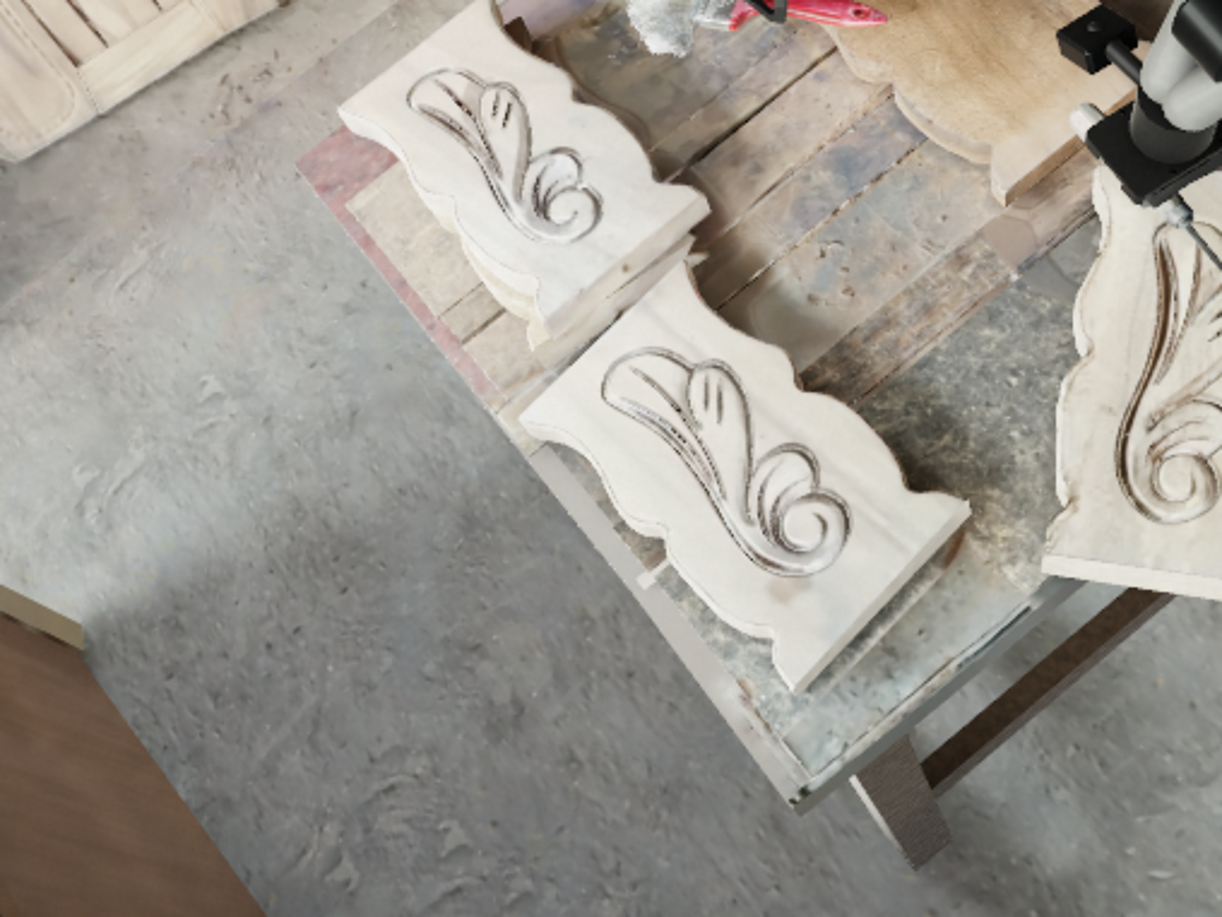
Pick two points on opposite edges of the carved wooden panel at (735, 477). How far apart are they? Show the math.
True span: about 17.4 cm
Edges: (666, 547), (820, 392)
Span in pixels = sqrt((820 - 666)^2 + (547 - 392)^2) = 218 px
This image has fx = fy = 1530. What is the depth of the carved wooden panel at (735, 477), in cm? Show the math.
Depth = focal length * true span / span in pixels = 1530 * 17.4 / 218 = 122.1 cm
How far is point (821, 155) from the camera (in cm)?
135.7
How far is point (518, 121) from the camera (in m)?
1.368
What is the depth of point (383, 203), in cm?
144.6
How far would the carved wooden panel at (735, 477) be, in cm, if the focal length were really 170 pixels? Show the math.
Depth = focal length * true span / span in pixels = 170 * 17.4 / 218 = 13.6 cm
